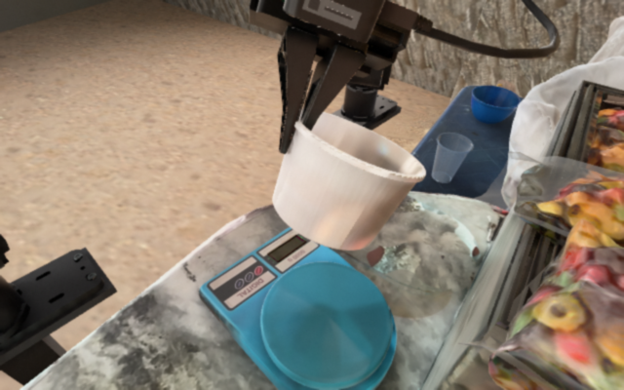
Operator: Say whether the white plastic tub at (349, 188) is located less than 9 centimeters from the camera that shot this.
Robot: no
Operator: What distance is the clear plastic cup at (460, 146) from the camera at in centimetres?
Robot: 72.5 centimeters
Operator: Please verify whether the lens is less than 70 centimeters from the spot at (44, 300).
Robot: yes
